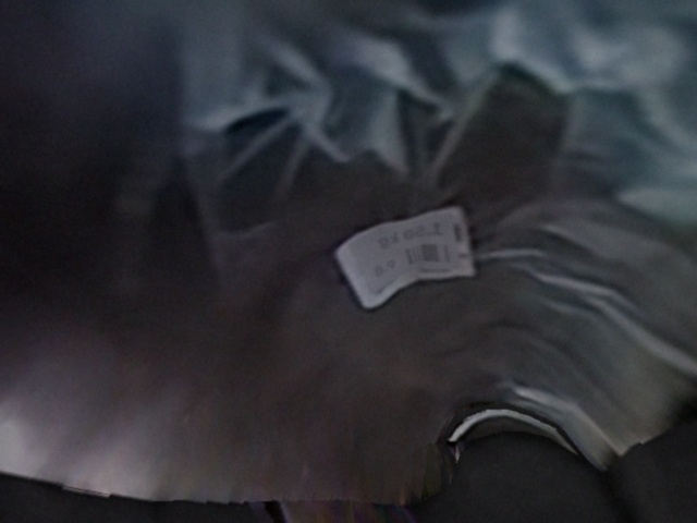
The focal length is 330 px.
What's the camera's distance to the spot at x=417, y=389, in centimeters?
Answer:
about 14.3 centimetres
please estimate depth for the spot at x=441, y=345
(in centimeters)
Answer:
about 13.3 centimetres
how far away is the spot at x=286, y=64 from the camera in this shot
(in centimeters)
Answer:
about 4.6 centimetres
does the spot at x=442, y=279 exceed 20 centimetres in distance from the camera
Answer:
no
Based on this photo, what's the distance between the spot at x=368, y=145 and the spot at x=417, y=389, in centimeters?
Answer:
about 11.2 centimetres
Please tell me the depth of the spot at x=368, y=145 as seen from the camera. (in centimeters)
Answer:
about 6.8 centimetres
